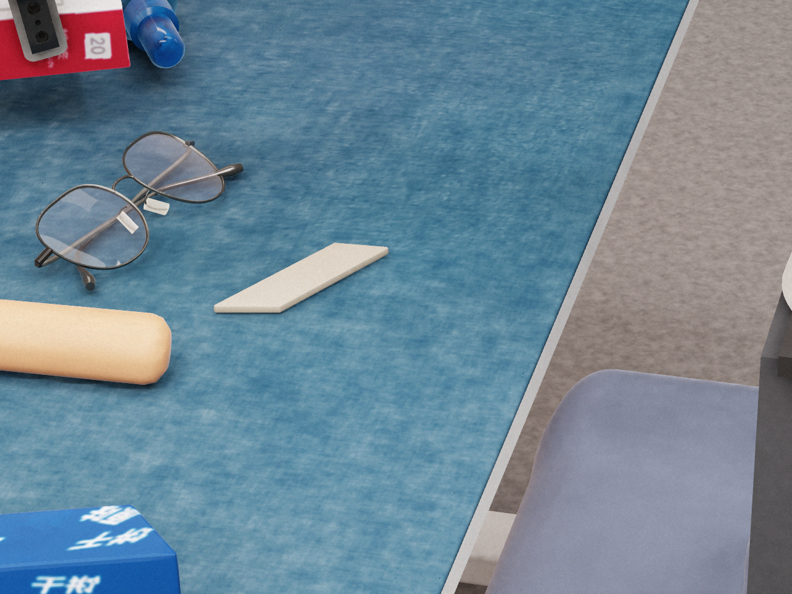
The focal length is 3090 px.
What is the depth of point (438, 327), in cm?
139.4
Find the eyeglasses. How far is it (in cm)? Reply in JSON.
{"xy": [109, 221], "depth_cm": 145.0}
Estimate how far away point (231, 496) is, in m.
1.274
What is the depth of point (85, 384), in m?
1.353
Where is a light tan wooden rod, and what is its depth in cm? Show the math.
Position in the image: (33, 331)
Edges: (80, 378), (87, 307)
Apparent size = sqrt((87 - 80)^2 + (378 - 307)^2) = 71 px
True size ≈ 3.1 cm
Depth = focal length * true size / apparent size = 3090 * 3.1 / 71 = 134.9 cm
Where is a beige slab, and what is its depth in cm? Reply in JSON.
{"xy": [337, 267], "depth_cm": 143.4}
